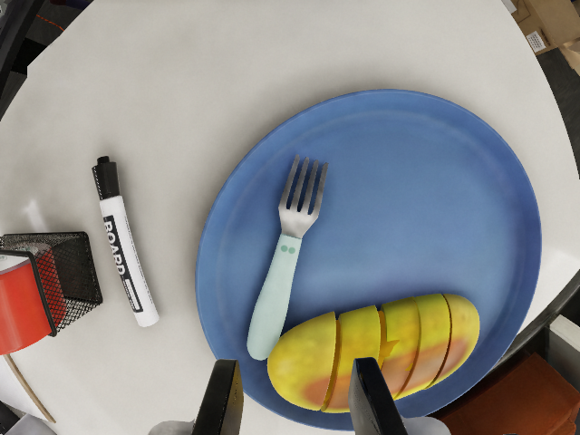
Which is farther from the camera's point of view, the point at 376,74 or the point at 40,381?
the point at 40,381

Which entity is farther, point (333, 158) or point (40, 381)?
point (40, 381)

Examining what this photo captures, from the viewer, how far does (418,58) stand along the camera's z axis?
142mm

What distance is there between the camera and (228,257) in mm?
164

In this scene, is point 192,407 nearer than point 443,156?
No

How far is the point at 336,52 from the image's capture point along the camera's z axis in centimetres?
14.4

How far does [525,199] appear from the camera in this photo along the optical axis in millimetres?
141

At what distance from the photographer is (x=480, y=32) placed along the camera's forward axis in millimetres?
134

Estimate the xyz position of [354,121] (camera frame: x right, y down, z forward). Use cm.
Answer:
(3.8, -5.5, 14.8)

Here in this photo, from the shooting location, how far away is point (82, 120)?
0.154 m

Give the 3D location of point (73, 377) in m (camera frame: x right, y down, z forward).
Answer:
(-0.244, 0.181, 0.200)

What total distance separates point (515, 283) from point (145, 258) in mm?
282

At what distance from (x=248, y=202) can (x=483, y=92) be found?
0.179 metres

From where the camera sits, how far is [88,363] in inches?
7.61

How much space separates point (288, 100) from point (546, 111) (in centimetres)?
21.6

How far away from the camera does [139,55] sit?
14.6 cm

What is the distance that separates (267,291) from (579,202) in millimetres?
296

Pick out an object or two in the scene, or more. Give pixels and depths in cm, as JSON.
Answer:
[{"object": "utensil", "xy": [265, 329], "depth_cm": 16.2}, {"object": "black wire mesh holder", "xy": [35, 273], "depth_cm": 11.1}]
